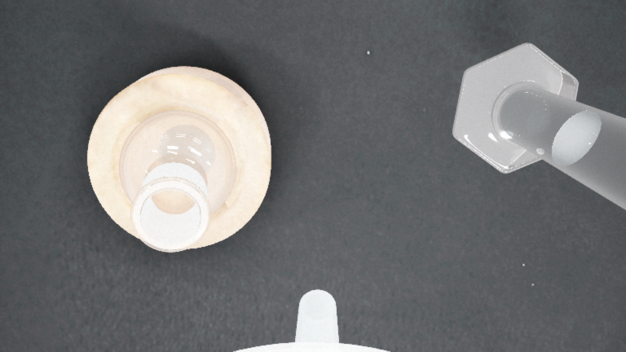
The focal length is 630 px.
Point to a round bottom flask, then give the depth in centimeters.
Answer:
[190,175], 22.5 centimeters

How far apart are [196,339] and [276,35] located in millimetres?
161

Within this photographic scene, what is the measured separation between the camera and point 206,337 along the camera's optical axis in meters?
0.33

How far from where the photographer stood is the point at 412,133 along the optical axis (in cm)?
30.7

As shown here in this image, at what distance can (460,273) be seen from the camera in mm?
330

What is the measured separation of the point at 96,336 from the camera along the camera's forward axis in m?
0.33

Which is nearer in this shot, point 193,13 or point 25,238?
point 193,13

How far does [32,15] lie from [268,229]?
146 mm

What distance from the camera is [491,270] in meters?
0.33

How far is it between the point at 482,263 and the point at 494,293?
0.02 meters

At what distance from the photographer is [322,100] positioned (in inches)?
11.82

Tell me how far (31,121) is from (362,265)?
17.4cm

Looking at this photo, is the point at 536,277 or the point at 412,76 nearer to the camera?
the point at 412,76

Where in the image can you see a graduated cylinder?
[535,97]

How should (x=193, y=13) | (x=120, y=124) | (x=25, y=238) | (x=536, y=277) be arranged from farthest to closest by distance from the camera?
(x=536, y=277)
(x=25, y=238)
(x=193, y=13)
(x=120, y=124)

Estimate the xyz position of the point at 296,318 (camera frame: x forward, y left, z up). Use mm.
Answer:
(331, 9, -74)

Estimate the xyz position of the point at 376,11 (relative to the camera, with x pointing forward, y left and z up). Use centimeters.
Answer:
(29.1, -2.9, 7.5)

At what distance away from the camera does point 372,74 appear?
11.75 inches

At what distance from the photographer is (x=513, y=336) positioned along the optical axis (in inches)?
13.46
